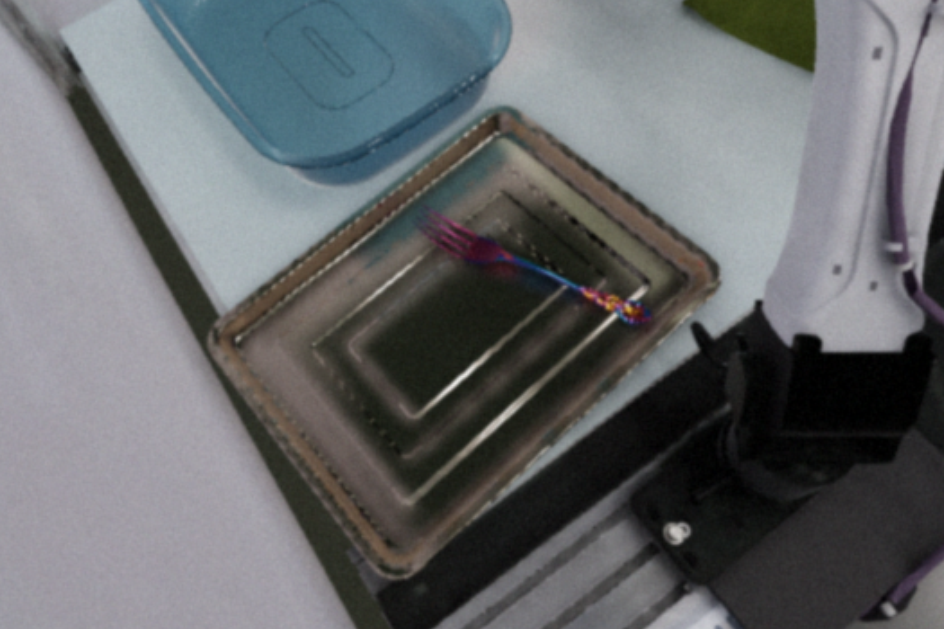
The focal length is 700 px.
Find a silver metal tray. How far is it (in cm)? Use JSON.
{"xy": [491, 369], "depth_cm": 55.4}
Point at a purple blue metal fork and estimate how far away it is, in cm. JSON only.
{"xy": [479, 252], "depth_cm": 59.9}
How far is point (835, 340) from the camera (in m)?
0.359
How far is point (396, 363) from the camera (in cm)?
56.6
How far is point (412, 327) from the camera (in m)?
0.578
